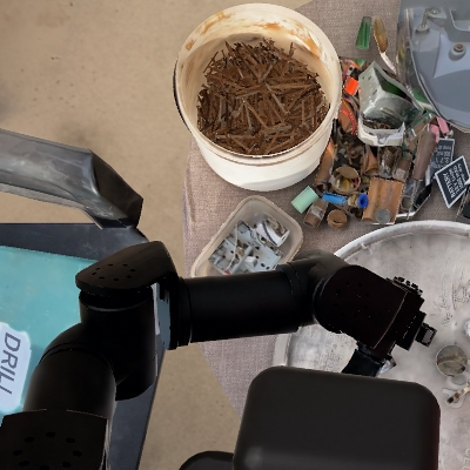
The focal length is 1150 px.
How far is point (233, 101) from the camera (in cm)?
163.3
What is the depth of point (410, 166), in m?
1.651
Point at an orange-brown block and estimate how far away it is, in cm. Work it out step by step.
Location: (383, 203)
Opposite edges: (377, 224), (387, 179)
Apparent span = sqrt((387 - 377)^2 + (224 - 179)^2) = 46 px
Real span: about 6.6 cm
Depth = focal length * real span / apparent span = 1150 * 6.6 / 46 = 165.0 cm
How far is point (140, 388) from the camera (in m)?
1.221
